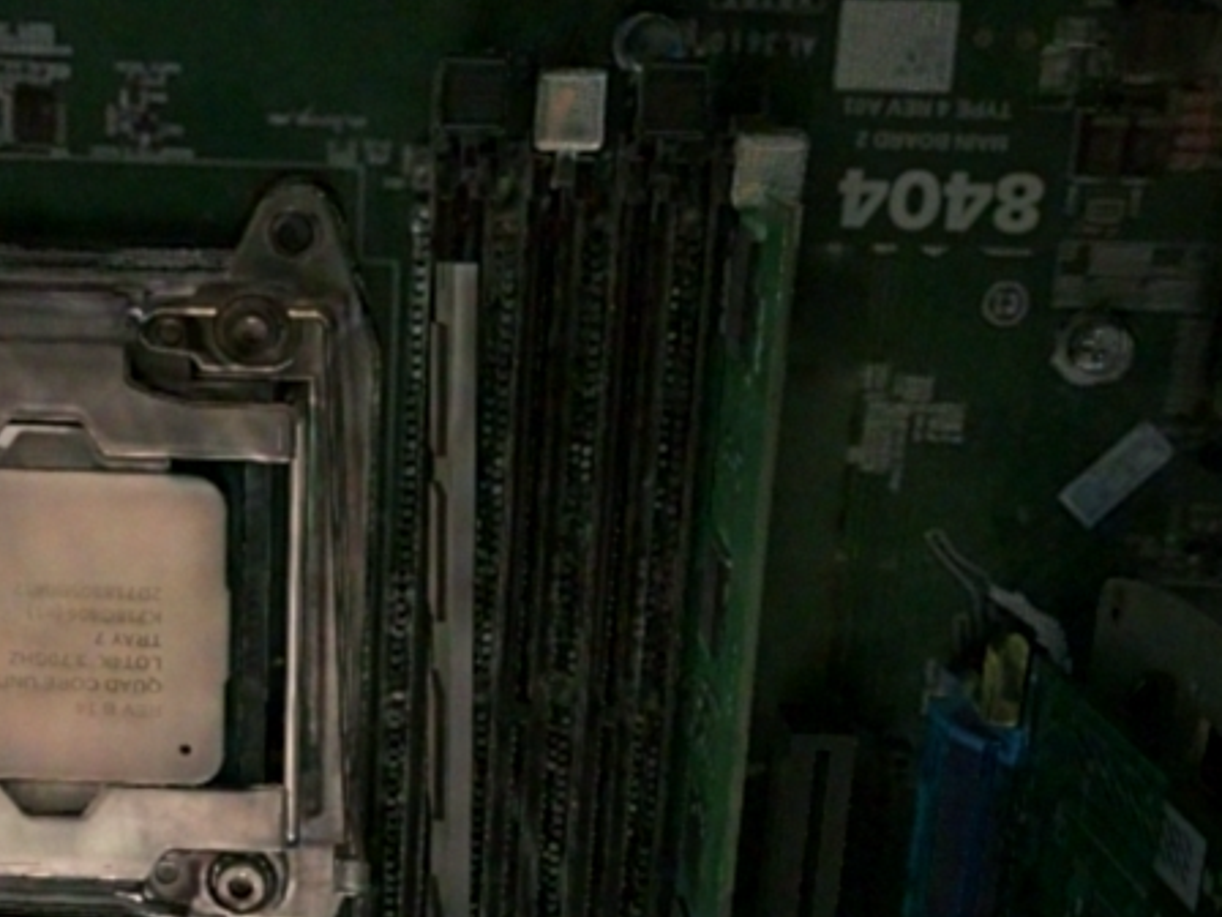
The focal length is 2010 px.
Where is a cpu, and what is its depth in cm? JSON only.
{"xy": [28, 571], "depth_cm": 23.7}
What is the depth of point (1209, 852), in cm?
18.7
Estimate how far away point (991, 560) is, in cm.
24.2
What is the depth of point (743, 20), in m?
0.224
